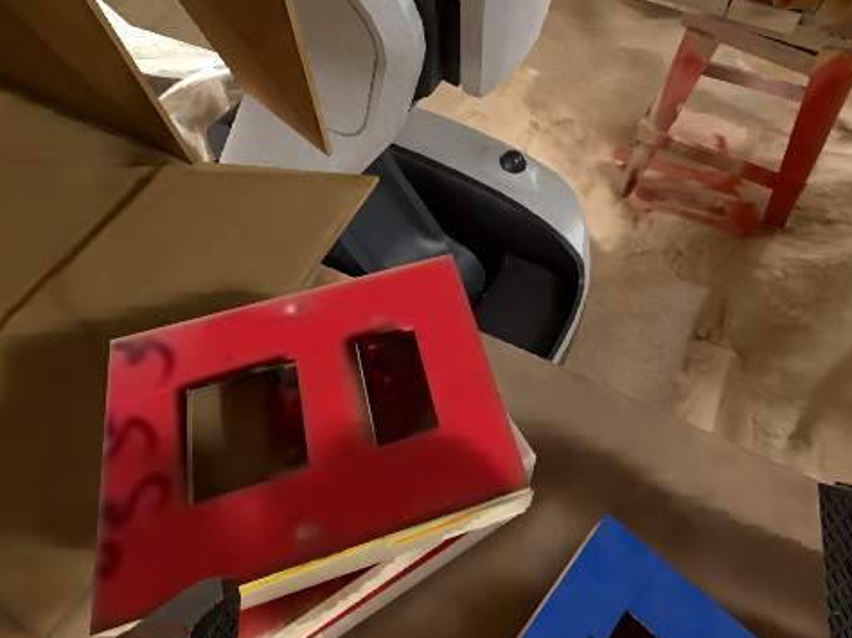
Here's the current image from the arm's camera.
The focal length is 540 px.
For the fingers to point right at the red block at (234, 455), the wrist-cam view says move up.
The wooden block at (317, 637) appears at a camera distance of 194 millimeters.
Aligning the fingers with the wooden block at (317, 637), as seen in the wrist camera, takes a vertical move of 51 millimeters down.
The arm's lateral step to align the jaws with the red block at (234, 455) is 96 millimeters left.
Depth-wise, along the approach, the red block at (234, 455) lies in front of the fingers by 72 millimeters.
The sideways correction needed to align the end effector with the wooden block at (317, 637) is 71 millimeters left.
